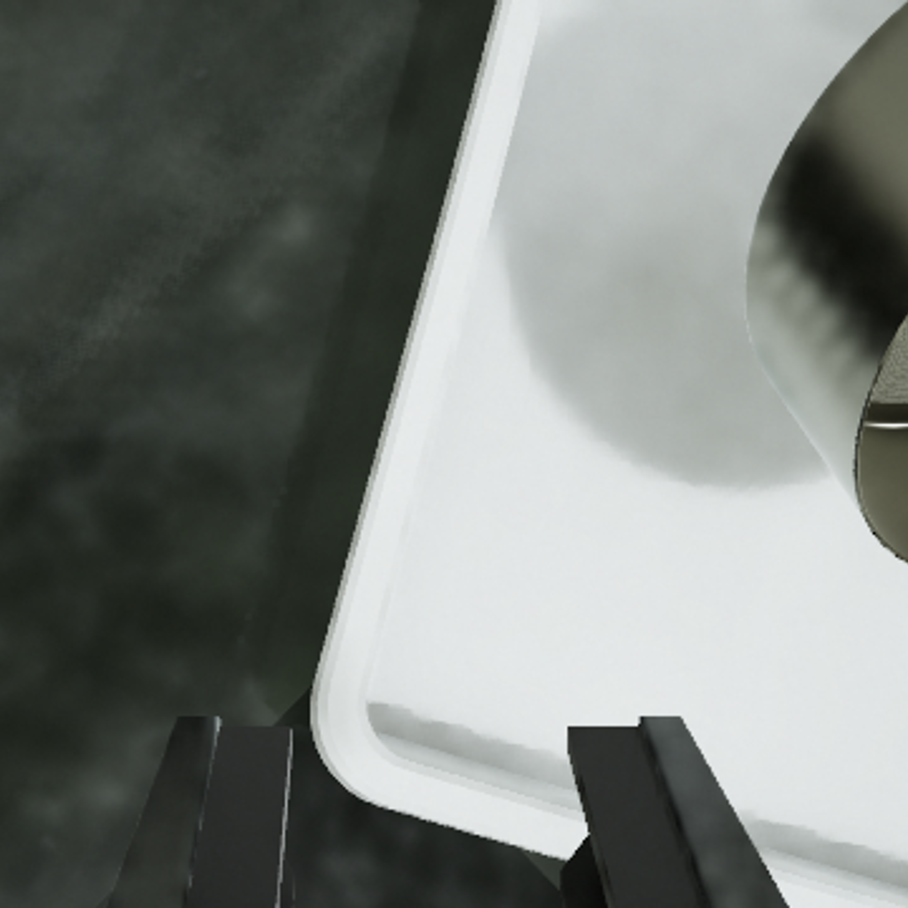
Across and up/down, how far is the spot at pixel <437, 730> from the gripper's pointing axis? right: 0.4 in, then down: 3.1 in
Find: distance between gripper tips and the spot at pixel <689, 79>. approx. 11.0 in
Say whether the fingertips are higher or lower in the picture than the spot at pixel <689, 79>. lower
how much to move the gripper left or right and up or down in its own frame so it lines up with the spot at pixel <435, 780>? right: 0.3 in, then down: 2.3 in
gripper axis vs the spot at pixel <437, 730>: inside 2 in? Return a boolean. false
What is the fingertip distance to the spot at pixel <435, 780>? approx. 4.8 in
